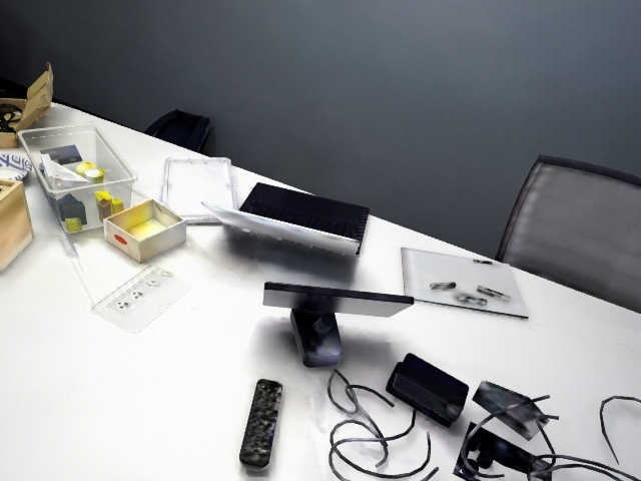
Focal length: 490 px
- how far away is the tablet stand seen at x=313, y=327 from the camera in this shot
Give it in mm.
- 946 mm
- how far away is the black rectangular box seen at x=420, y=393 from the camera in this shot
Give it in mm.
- 844 mm
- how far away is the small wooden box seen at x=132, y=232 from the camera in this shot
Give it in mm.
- 1158 mm
